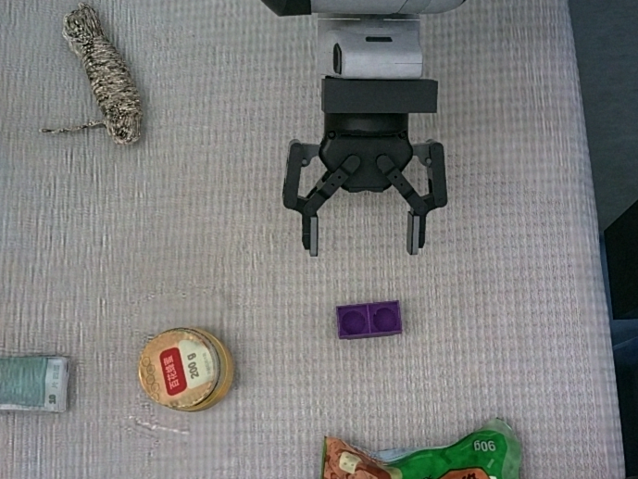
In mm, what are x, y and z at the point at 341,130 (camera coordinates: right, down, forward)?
(19, -93, 712)

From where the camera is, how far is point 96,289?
88.9cm

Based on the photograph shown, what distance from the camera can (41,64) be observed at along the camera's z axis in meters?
0.954

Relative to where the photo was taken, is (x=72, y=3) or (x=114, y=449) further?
(x=72, y=3)

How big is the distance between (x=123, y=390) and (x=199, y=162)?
0.256 m

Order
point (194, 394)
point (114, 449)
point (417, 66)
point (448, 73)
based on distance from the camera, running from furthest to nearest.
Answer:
point (448, 73), point (114, 449), point (194, 394), point (417, 66)

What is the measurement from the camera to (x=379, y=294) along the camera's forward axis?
86.6cm

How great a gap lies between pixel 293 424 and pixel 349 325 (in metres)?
0.115

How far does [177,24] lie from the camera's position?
95.4 cm

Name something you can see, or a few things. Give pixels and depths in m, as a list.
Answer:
- purple brick (369, 314): 0.838 m

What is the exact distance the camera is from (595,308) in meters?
0.841

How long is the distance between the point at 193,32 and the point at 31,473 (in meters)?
0.507

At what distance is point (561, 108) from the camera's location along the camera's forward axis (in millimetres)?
896

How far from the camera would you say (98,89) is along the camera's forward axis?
90.0cm

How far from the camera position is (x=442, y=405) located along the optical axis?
83.4 centimetres

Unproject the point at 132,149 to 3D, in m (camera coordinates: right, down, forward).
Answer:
(-0.205, -0.099, 0.922)

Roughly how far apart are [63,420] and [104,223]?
0.210 metres

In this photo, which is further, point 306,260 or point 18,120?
point 18,120
